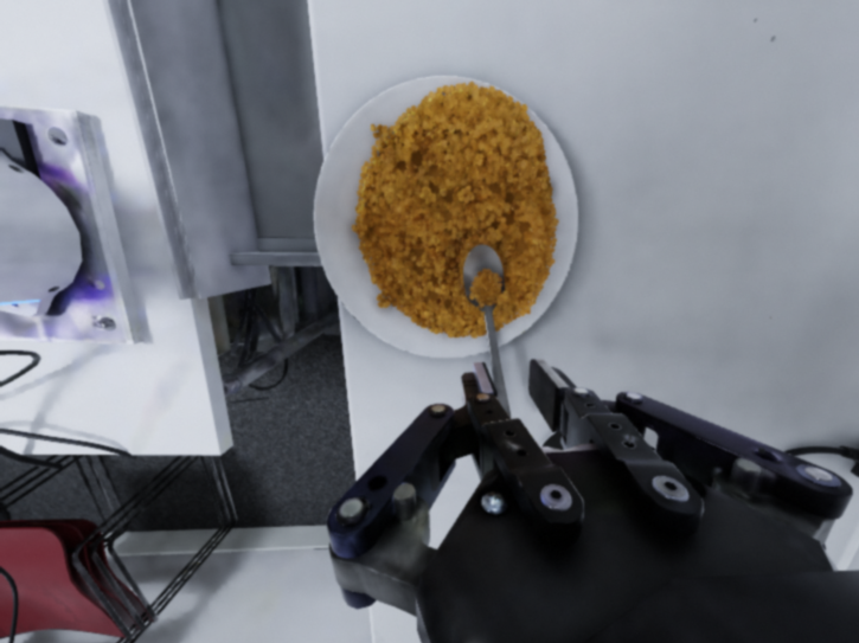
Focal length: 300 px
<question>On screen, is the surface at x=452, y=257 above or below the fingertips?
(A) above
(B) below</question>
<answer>(A)</answer>
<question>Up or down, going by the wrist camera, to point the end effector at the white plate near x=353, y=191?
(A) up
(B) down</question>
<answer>(A)</answer>
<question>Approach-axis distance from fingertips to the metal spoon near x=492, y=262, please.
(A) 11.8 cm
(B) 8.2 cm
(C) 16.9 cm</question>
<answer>(B)</answer>
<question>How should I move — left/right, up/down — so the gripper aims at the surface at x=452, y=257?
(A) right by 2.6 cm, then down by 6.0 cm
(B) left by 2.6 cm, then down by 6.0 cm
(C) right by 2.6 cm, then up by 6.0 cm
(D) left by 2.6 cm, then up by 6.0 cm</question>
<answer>(D)</answer>
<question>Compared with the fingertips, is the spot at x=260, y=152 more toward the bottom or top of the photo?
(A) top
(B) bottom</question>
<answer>(A)</answer>
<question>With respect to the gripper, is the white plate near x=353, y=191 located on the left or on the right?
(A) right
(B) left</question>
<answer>(B)</answer>
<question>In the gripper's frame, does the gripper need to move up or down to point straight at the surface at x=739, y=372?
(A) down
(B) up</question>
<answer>(A)</answer>
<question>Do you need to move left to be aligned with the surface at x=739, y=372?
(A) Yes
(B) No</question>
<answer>(B)</answer>
